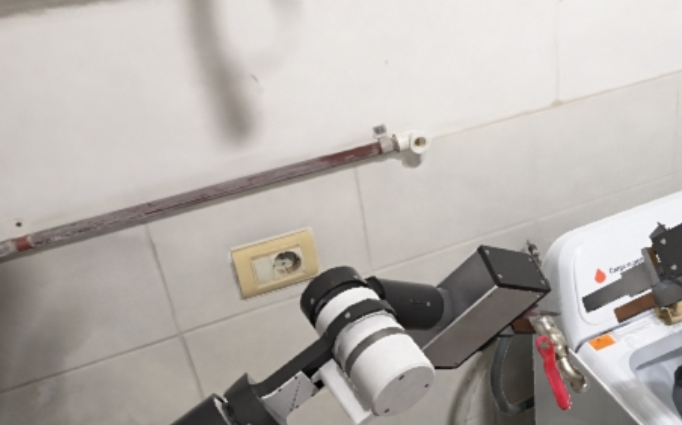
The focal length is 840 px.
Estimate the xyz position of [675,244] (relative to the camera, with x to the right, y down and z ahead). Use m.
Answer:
(0.302, 0.029, 0.727)

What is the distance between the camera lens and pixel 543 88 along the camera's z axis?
132.3 cm

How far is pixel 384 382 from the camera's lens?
60.5 cm

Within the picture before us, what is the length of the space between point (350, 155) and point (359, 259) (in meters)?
0.19

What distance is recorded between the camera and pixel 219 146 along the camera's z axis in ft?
3.98

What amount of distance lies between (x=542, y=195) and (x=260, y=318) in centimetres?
50.7

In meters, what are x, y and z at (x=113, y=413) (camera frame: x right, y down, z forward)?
(-0.332, 0.304, 1.343)

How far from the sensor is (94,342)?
50.54 inches

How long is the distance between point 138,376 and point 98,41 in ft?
1.65

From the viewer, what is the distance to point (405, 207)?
1.34m

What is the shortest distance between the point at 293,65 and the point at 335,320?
618 millimetres

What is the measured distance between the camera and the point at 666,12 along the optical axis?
1.33m

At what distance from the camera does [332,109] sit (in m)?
1.24

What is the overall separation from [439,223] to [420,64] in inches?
10.72

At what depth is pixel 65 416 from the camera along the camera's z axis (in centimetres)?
132.1

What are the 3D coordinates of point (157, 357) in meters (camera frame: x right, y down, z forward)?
(-0.265, 0.218, 1.324)

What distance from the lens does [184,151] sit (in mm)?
1202
